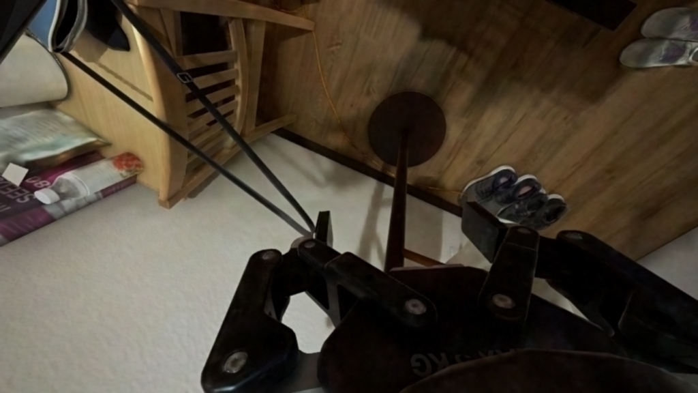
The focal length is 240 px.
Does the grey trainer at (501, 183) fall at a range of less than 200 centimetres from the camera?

yes

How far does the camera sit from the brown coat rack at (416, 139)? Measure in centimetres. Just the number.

122.1

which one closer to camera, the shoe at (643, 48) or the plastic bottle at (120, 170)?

plastic bottle

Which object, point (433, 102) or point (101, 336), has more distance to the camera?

point (433, 102)

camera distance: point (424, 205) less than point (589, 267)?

no

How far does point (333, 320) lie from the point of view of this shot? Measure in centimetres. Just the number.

10.0

